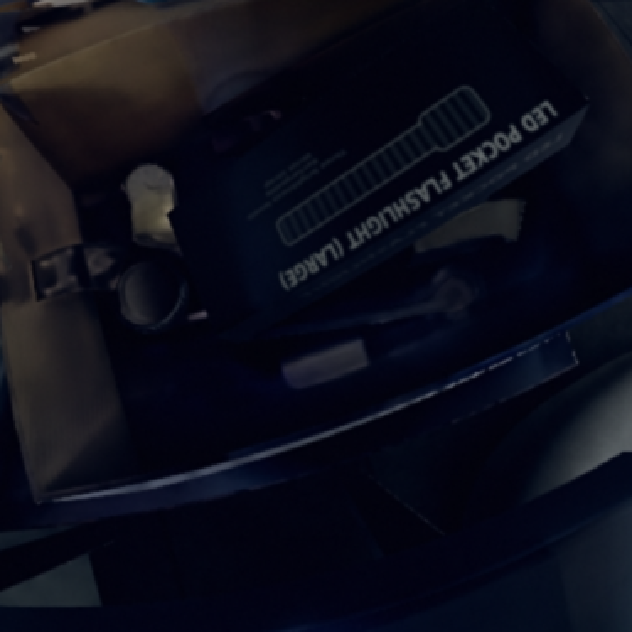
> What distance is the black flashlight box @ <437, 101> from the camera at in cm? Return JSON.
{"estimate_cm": 19.3}
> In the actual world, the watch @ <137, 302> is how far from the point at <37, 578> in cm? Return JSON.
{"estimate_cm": 49.4}
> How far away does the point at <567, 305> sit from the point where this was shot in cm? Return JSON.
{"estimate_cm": 28.4}
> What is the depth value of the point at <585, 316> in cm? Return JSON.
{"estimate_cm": 16.4}
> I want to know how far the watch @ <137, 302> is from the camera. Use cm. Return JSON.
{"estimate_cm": 26.9}
